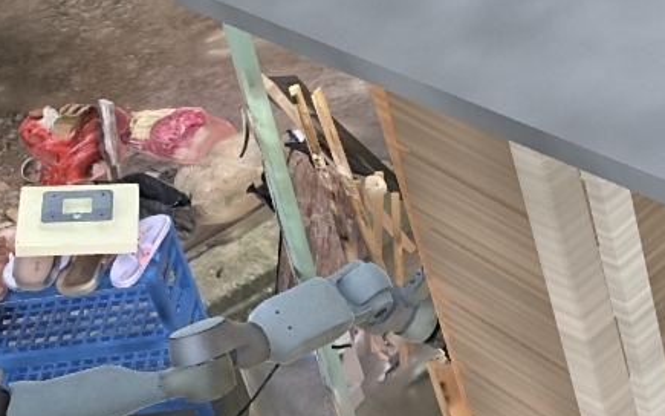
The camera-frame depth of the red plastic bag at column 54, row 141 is 4.69 m.
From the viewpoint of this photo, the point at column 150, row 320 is 4.14 m away.
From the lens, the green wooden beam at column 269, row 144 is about 4.04 m away.
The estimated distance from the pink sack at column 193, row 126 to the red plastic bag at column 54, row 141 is 0.30 m.
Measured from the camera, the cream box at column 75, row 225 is 4.00 m away.
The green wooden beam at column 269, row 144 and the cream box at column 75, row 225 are 0.35 m apart.
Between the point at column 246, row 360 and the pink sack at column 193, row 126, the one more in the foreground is the point at column 246, row 360.
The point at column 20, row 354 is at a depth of 4.16 m.
